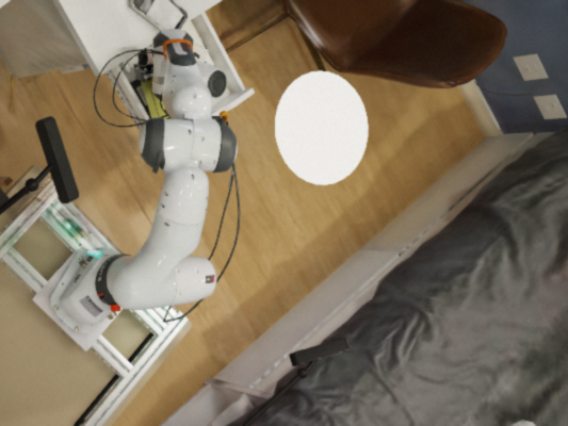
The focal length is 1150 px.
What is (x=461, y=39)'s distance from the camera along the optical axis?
3631 mm

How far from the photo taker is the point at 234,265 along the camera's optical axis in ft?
13.30

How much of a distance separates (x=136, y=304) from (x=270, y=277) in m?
1.59

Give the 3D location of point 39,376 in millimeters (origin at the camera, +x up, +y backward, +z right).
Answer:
(-407, -2879, -608)

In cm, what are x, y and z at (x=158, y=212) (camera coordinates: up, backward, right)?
(0.1, -252.6, -27.5)

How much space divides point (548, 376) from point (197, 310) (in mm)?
1196

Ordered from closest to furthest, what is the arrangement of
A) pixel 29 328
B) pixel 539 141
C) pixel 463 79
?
pixel 29 328 → pixel 463 79 → pixel 539 141

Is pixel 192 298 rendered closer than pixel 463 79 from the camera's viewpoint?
Yes

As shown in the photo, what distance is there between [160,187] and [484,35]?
1178 mm

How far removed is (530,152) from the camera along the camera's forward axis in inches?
164.27

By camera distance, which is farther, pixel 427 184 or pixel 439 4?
pixel 427 184

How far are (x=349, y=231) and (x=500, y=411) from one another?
98.7cm

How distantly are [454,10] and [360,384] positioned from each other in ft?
4.05

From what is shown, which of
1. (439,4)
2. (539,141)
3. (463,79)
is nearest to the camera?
(463,79)

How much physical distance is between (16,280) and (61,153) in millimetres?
628

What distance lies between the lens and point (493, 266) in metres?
3.74

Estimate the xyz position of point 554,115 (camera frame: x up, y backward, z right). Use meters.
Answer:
(0.365, -4.313, 1.013)

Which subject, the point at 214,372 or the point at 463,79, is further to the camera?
the point at 214,372

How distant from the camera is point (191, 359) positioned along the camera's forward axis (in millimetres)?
3963

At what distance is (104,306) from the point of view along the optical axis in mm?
2819

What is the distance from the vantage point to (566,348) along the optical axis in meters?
3.82

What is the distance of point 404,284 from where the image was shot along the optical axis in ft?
12.22

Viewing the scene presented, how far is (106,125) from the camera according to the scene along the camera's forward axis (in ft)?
12.39
